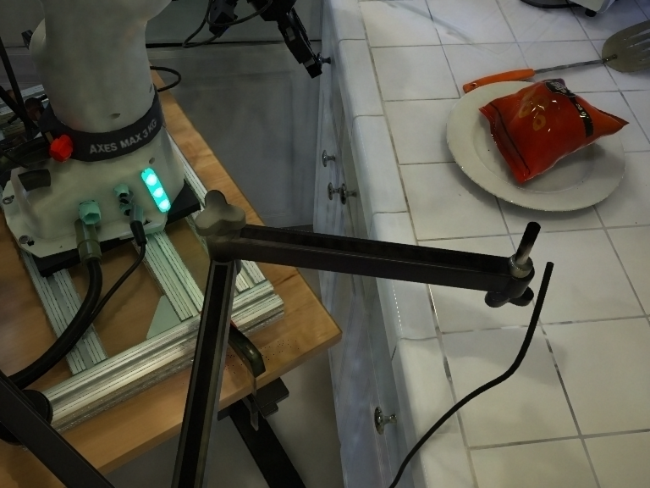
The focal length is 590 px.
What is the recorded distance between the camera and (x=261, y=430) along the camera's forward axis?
4.598 feet

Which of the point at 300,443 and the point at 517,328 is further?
the point at 300,443

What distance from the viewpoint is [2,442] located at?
2.039 feet

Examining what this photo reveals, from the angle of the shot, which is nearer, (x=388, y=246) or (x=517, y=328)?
(x=388, y=246)

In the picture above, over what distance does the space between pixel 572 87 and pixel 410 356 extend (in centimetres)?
47.3

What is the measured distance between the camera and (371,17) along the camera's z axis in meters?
0.876

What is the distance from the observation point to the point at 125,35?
53.1 cm

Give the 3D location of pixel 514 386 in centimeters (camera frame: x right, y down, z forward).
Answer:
(17.6, 13.3, 55.3)

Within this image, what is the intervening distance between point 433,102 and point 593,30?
30.9 cm

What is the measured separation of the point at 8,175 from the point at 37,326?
0.207 metres

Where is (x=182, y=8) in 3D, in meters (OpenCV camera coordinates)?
(-0.262, -0.432, 1.092)

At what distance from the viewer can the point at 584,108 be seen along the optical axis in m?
0.652

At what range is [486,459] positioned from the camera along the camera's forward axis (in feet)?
1.684

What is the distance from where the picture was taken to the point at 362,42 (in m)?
0.841

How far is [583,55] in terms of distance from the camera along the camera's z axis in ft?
2.779

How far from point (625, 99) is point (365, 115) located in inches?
14.04

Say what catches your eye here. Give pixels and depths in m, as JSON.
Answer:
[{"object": "thin cord", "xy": [136, 262], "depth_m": 0.667}, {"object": "red snack bag", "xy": [540, 113], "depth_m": 0.658}, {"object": "spatula", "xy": [609, 57], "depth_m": 0.835}, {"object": "thick cord", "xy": [89, 301], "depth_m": 0.638}]
